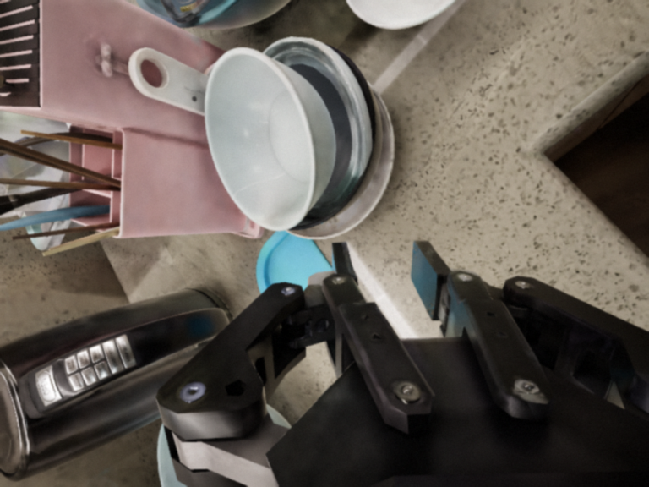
What is the distance between the camera and the chopstick located at (x=67, y=184) (centimetres)? Tell me briefly.
29.7 cm.

What's the depth to the blue utensil located at (x=78, y=213) (centimetres)? Answer in a sentence.
That's 35.6 cm.

How far is the white utensil located at (x=188, y=96) from me, looking through this camera (centimetres)? Tell me briefly.
Estimated at 32.1 cm.

Could you estimate how far pixel (x=565, y=279) is from the camera (centimetres)? Tell me briefly.
Close to 28.7 cm.

Pixel (x=261, y=125) or pixel (x=535, y=440), which one's closer? Answer in a sentence.
Pixel (x=535, y=440) is closest.

Is pixel (x=114, y=97) more remote from the camera than the pale bowl located at (x=280, y=138)?
No.

